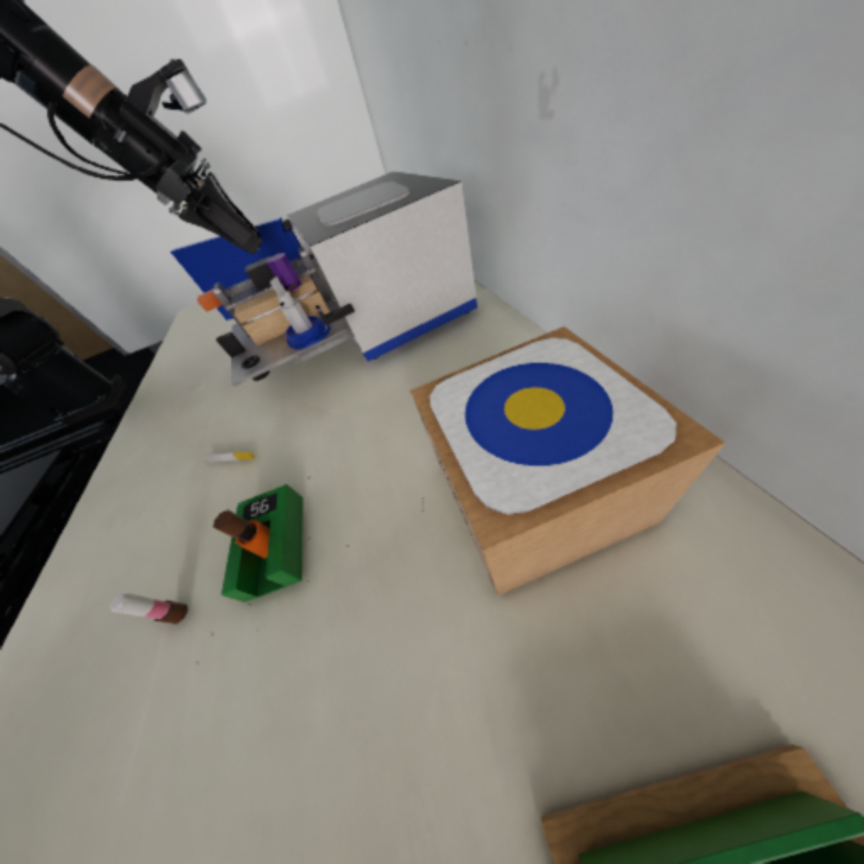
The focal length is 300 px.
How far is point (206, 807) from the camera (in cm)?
19.3
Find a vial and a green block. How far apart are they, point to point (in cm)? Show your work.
Vial: pixel (172, 610), depth ≈ 26.9 cm
Green block: pixel (255, 562), depth ≈ 28.3 cm
Offset across the image ≈ 7.6 cm
Depth offset = 28.3 - 26.9 = 1.4 cm
Straight-line distance = √(offset across the image² + depth offset²) = √(7.6² + 1.4²) = 7.7 cm
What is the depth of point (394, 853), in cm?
16.4
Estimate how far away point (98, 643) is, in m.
0.28
